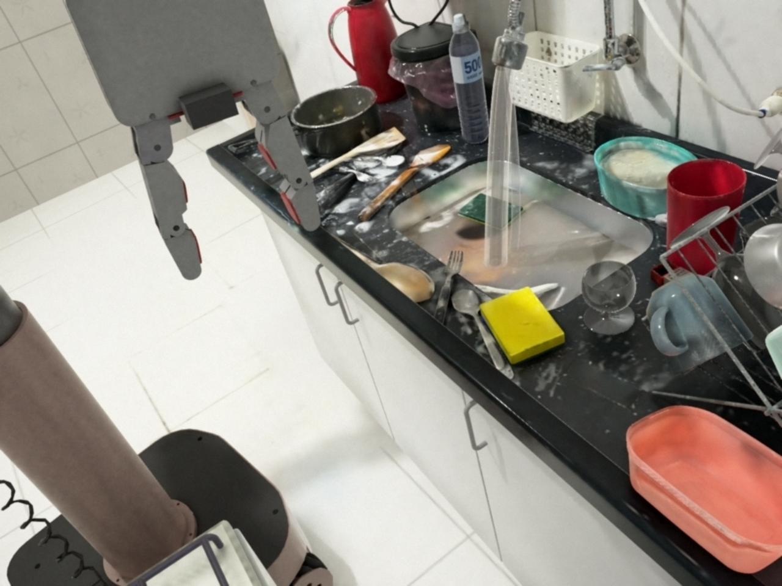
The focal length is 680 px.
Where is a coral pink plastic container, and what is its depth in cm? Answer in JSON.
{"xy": [718, 511], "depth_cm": 64.4}
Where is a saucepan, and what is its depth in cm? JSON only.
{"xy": [333, 127], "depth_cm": 135.1}
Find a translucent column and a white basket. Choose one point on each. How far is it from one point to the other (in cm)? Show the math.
Translucent column: pixel (503, 97), depth: about 94.5 cm
White basket: pixel (580, 85), depth: about 110.4 cm
Difference in the image plane: about 16.4 cm
Depth difference = 110.4 - 94.5 = 15.9 cm
Straight-line distance = sqrt(difference in the image plane^2 + depth difference^2) = sqrt(16.4^2 + 15.9^2) = 22.8 cm
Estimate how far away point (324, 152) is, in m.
1.39
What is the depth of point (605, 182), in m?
1.04
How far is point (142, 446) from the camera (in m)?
1.95
